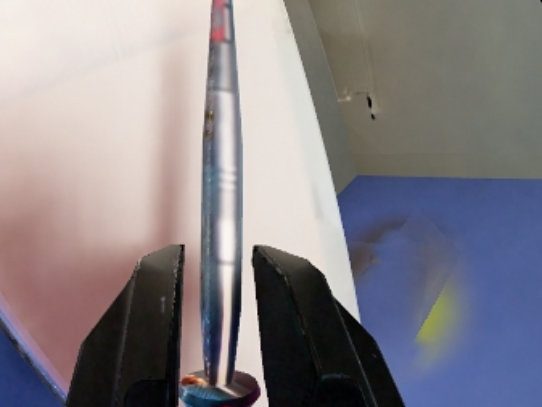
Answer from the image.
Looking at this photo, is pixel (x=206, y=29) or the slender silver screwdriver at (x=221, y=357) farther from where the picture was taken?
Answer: pixel (x=206, y=29)
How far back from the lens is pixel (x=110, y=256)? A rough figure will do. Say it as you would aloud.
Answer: five inches
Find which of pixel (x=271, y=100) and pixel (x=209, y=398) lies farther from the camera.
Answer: pixel (x=271, y=100)
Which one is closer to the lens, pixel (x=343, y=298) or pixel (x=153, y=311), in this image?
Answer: pixel (x=153, y=311)
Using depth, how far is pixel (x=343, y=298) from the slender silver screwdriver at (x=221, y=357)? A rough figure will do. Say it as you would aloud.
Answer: five inches
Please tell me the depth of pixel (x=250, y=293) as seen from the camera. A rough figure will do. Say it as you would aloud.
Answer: six inches
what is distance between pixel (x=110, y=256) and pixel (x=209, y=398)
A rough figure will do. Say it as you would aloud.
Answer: two inches
